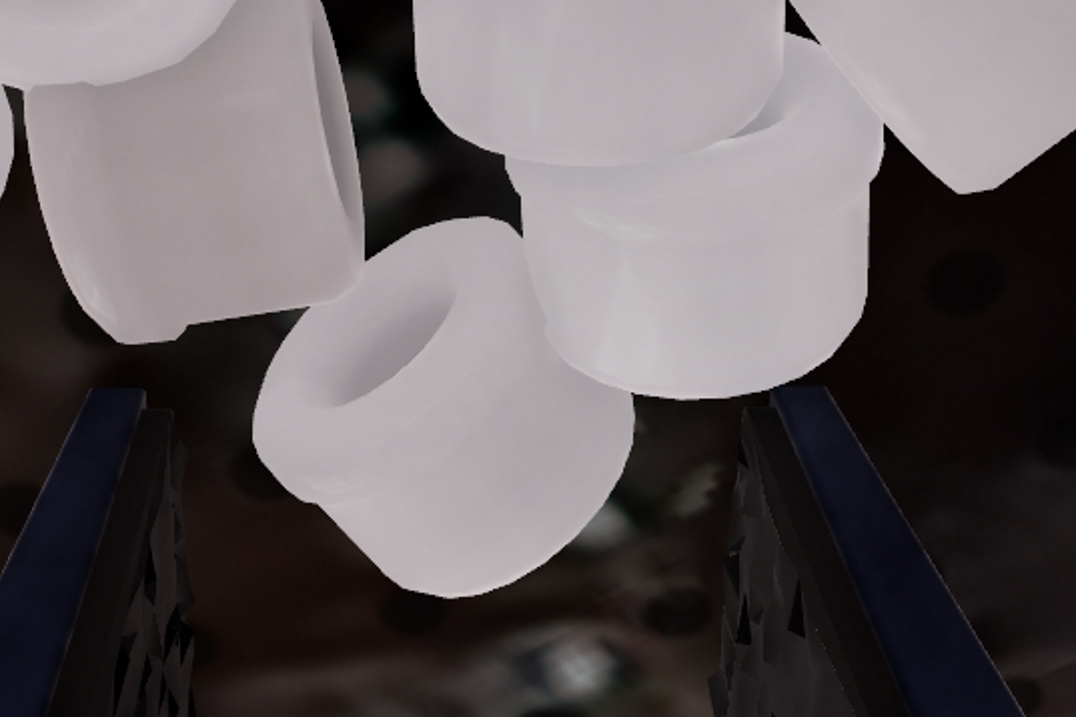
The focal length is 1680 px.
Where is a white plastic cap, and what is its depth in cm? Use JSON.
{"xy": [409, 417], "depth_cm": 10.6}
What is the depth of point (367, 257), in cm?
12.5
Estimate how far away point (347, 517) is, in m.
0.11
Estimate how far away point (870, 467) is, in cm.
10.3
